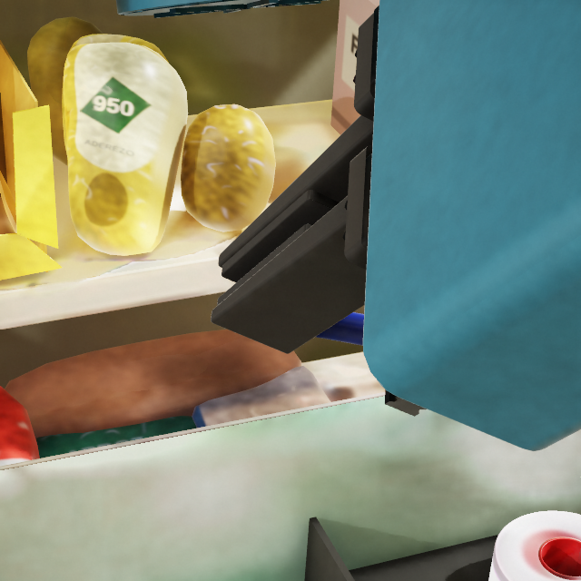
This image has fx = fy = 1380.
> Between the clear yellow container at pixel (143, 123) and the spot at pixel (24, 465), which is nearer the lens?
the spot at pixel (24, 465)
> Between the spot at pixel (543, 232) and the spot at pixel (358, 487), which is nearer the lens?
the spot at pixel (543, 232)
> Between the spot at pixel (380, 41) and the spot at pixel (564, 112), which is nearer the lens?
the spot at pixel (564, 112)
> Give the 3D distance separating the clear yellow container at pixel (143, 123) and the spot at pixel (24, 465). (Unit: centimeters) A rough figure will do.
63 cm
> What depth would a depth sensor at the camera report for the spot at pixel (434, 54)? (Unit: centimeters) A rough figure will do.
27 cm
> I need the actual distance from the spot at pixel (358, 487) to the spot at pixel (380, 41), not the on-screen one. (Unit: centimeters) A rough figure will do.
31 cm
